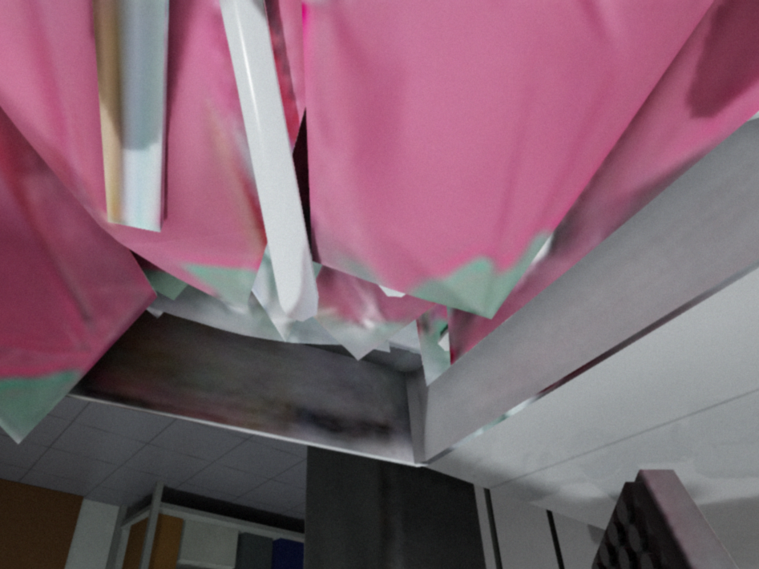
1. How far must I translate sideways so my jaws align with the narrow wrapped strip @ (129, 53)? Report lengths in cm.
For the fingers to line up with the narrow wrapped strip @ (129, 53), the hand should shift 2.6 cm left.
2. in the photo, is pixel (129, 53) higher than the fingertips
Yes.
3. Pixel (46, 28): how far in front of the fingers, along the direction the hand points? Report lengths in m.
The forward distance from the fingertips along the tool axis to pixel (46, 28) is 0.040 m.
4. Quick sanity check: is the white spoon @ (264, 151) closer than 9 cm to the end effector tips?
Yes
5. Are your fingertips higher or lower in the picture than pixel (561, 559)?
The fingertips are higher in the picture.
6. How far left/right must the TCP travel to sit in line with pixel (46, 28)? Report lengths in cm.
Relative to the jaws, the side-to-side position of pixel (46, 28) is 4.1 cm left.
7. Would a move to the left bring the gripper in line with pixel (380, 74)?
No
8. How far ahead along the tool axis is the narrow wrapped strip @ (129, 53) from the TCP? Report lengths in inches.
Moving straight along its axis, the tool tip reaches the level of the narrow wrapped strip @ (129, 53) after 1.4 in.
